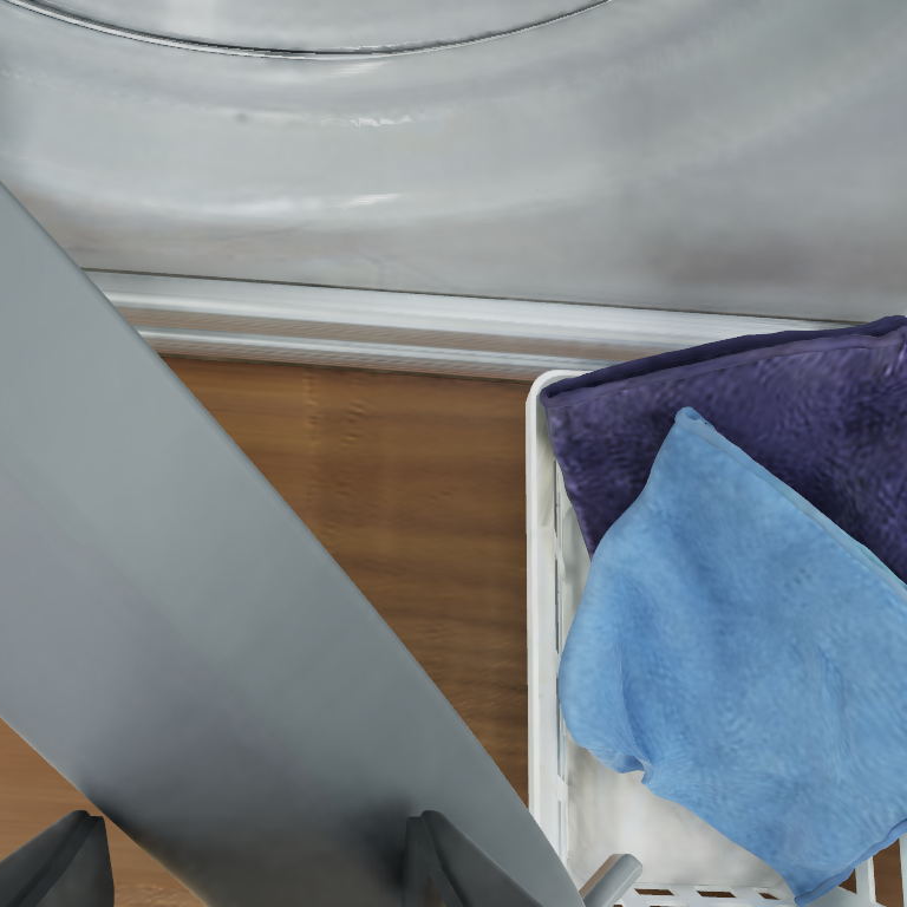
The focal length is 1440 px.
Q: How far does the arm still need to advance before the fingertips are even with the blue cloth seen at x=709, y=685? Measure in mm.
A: Approximately 171 millimetres
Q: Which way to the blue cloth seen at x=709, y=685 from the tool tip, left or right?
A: Right
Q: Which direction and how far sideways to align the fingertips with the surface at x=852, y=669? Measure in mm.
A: Right 130 millimetres
